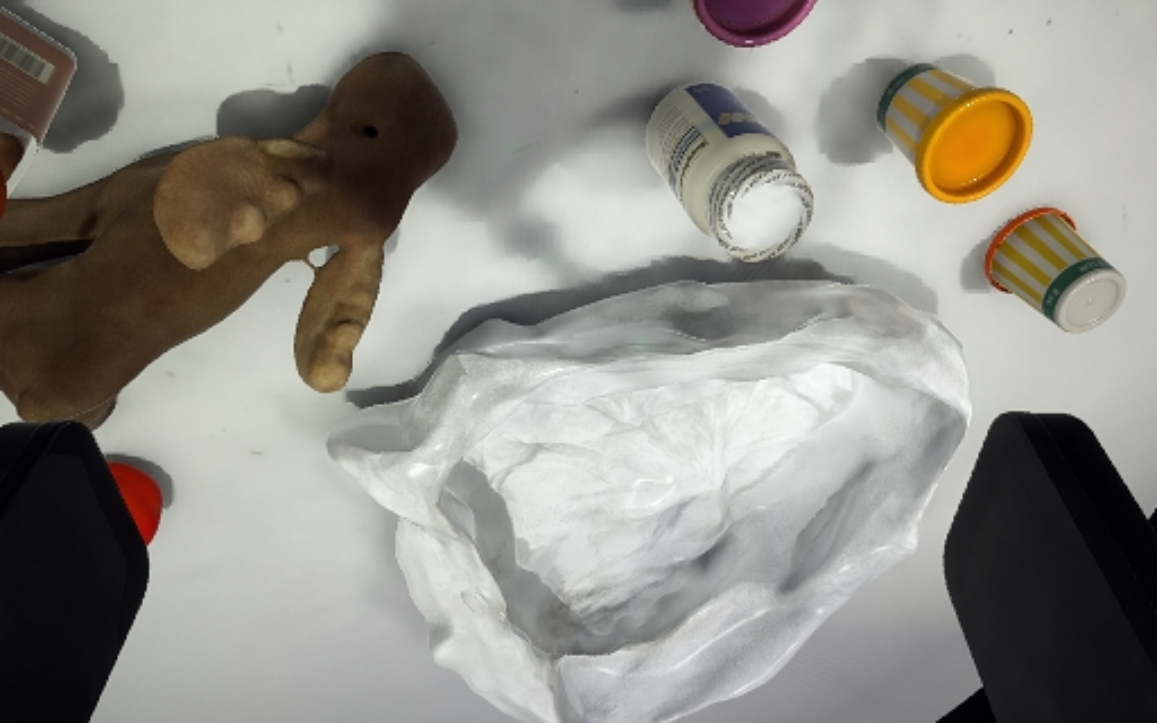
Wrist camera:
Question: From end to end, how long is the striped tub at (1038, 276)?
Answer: 6 cm

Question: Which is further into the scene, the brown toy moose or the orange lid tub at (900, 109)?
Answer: The orange lid tub

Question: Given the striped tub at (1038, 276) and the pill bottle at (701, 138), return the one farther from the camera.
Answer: The striped tub

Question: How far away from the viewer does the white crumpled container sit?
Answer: 54 cm

